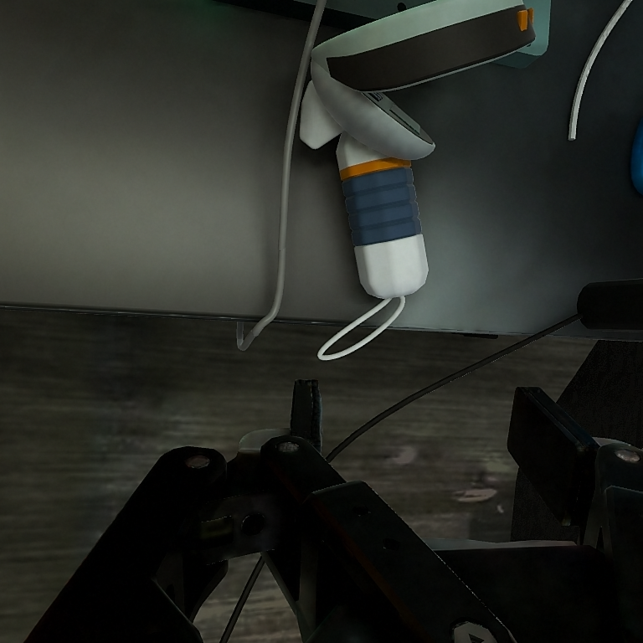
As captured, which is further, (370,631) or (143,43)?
(143,43)

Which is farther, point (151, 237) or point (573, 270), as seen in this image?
point (573, 270)

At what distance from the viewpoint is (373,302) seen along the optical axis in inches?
11.29

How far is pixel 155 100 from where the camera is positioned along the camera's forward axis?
0.247m

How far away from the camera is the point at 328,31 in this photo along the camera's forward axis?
0.275 metres

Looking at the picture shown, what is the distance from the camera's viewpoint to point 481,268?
30.9 centimetres

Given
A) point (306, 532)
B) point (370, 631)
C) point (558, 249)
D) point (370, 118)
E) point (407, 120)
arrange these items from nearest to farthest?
point (370, 631) < point (306, 532) < point (370, 118) < point (407, 120) < point (558, 249)

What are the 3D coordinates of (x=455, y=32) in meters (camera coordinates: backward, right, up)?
(-0.196, 0.048, 0.103)

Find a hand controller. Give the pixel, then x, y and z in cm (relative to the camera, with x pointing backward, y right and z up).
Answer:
(420, 48), at (-19.8, 3.6, 9.8)

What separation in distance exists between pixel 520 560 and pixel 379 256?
0.587 ft

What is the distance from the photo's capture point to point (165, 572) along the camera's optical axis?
0.086 meters

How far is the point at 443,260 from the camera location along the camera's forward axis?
30.1 centimetres

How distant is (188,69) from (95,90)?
4.3cm

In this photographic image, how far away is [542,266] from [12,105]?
281mm

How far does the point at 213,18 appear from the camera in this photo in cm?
25.5

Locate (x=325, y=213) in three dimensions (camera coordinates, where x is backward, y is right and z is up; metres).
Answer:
(-0.276, 0.002, 0.054)

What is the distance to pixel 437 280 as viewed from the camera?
0.300 metres

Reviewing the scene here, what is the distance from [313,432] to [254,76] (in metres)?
0.198
